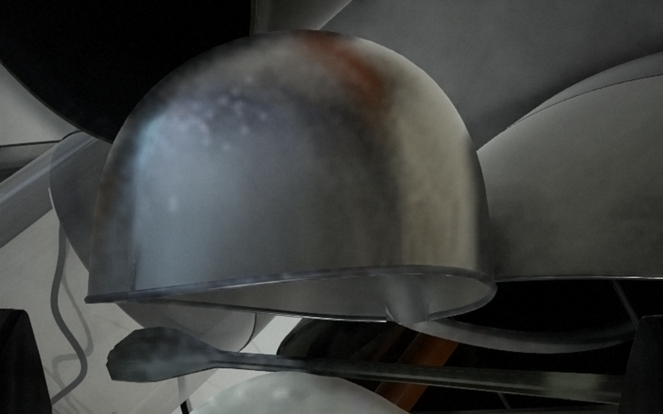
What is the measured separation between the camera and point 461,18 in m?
0.319

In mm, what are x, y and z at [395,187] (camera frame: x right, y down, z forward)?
(8, -2, 99)

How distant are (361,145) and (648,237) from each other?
0.089 m

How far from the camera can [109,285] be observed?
105 mm

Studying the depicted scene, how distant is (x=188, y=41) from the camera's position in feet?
1.158

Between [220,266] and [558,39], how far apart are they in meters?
0.241

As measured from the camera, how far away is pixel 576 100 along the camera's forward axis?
10.03 inches

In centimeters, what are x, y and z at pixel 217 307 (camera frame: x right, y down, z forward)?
(-2.2, 2.0, 15.1)

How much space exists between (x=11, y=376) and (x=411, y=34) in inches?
10.49

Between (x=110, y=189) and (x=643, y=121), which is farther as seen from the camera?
(x=643, y=121)

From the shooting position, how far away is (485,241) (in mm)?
114

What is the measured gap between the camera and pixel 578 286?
289 mm

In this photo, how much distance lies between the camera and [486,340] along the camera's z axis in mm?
165

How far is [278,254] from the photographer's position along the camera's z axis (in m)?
0.094

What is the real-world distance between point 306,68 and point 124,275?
0.037m

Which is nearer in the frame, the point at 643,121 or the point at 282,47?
the point at 282,47

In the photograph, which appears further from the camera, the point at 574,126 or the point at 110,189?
the point at 574,126

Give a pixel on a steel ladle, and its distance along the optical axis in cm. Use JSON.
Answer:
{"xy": [249, 183], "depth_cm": 9.6}
